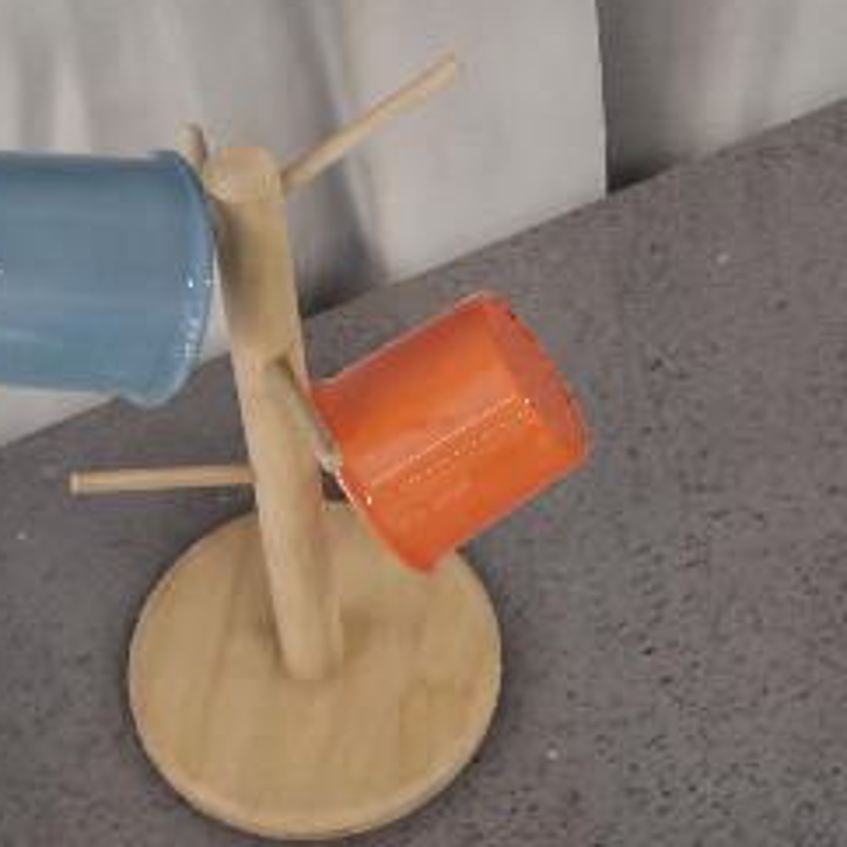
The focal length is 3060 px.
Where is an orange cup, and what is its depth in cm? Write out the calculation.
Location: (484, 421)
Edges: (392, 343), (506, 514)
Apparent size = √((506 − 392)² + (514 − 343)²) = 206 px
True size ≈ 6.6 cm
Distance from the camera = focal length × true size ÷ apparent size = 3060 × 6.6 ÷ 206 = 98.0 cm
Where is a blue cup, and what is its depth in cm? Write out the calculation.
Location: (106, 316)
Edges: (56, 151), (56, 391)
Apparent size = 391 − 151 = 240 px
True size ≈ 6.7 cm
Distance from the camera = focal length × true size ÷ apparent size = 3060 × 6.7 ÷ 240 = 85.4 cm
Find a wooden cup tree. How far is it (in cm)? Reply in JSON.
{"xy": [306, 659], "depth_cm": 106.0}
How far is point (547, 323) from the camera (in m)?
1.18
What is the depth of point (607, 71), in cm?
121.5
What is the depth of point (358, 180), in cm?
117.0
